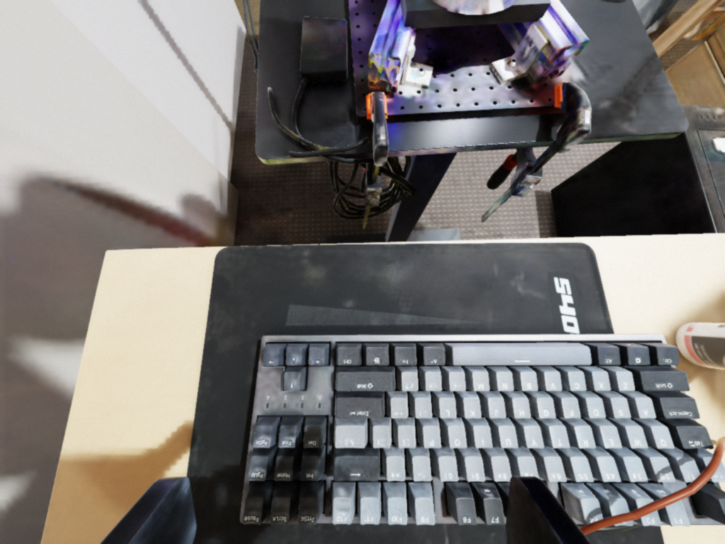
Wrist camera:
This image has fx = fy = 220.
Question: delta depth the small black box at pixel <328, 41> vs the point at <623, 261>? [centimetres] Round it.
Answer: 9 centimeters.

Question: Quick one: the cable at pixel <721, 441> or the point at <47, 52>, which is farther out from the camera?
Answer: The point at <47, 52>.

Question: Is it more than 9.1 centimeters from the camera to the point at <98, 441>? Answer yes or no.
Answer: Yes.

Question: So how far away from us is the point at <201, 244> in this picture? [centimetres] Round it.
Answer: 82 centimeters.

Question: Estimate depth: the point at <308, 492>. [centimetres] Round it.
Answer: 16 centimeters.

Question: Using depth, how far is the point at <308, 492> from the cable at pixel <721, 441>? [centimetres] Round it.
Answer: 31 centimeters.

Question: Measure the straight-line distance from the small black box at pixel <328, 41> to the point at <201, 244>. [centimetres] Round it.
Answer: 79 centimeters.

